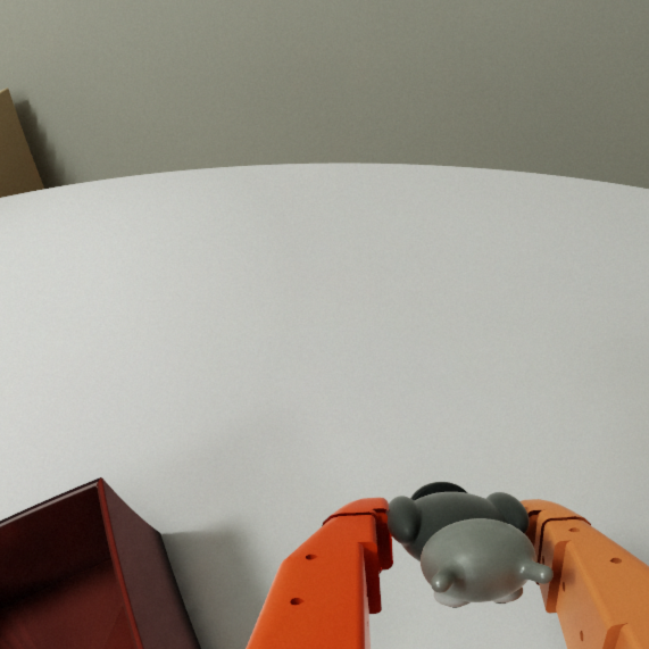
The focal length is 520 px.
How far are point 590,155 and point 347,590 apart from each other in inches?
30.43

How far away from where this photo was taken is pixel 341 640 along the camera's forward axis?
49 millimetres

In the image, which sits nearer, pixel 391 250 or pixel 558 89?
pixel 391 250

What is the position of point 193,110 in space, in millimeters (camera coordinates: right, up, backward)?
(-214, 341, -778)

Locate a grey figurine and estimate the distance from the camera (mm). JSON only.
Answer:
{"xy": [494, 559], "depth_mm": 57}

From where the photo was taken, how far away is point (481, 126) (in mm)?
693

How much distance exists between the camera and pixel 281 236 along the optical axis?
356 mm

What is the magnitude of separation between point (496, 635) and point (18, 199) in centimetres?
60.5

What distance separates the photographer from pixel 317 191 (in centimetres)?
40.1

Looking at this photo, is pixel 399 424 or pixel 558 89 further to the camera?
pixel 558 89

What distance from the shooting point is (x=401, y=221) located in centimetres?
35.4

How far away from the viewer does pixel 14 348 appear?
0.313 meters

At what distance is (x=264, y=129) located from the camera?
0.778 metres

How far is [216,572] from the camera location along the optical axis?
185 mm

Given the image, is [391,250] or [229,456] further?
[391,250]

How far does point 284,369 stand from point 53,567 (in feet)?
0.470

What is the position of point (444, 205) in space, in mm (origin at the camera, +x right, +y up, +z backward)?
(84, 87, -366)

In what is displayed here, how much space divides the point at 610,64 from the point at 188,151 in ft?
2.138
